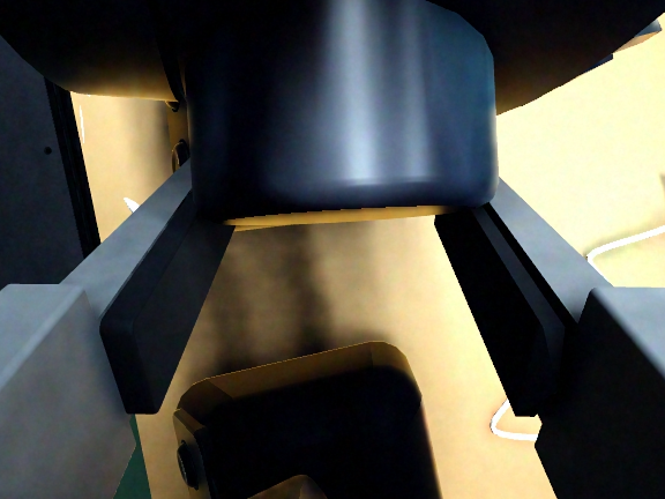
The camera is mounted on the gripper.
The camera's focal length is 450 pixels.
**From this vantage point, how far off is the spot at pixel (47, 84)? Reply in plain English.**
596 mm from the camera.

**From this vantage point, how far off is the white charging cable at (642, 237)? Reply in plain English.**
251 mm from the camera.

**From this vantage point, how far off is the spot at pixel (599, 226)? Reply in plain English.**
265 mm from the camera.

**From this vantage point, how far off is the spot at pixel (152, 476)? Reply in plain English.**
236 mm from the camera.

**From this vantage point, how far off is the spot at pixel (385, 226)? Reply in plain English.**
249 mm from the camera.

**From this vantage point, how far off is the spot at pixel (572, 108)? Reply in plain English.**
261 mm from the camera.

